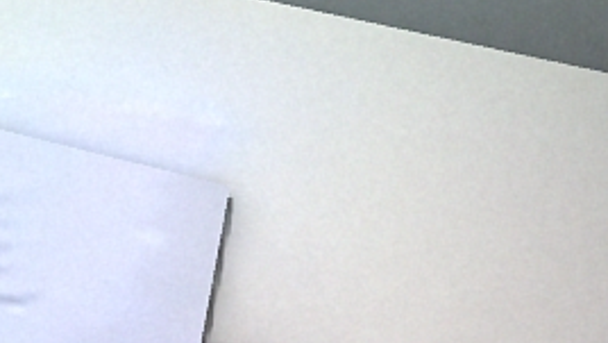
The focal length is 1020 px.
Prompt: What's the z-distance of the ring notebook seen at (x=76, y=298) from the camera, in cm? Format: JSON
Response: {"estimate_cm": 50.0}

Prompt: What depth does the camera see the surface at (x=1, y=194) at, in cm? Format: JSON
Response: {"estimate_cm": 52.1}

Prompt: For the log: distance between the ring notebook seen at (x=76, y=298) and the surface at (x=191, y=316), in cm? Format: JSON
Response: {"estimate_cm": 5.9}

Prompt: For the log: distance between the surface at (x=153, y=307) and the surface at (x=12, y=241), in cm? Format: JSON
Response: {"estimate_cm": 8.0}

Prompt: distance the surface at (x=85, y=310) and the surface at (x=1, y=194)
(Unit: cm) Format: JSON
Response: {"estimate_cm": 7.9}

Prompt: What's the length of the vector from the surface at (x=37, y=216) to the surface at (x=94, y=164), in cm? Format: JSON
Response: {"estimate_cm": 4.5}

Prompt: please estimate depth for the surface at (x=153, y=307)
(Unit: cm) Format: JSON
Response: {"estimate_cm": 50.8}

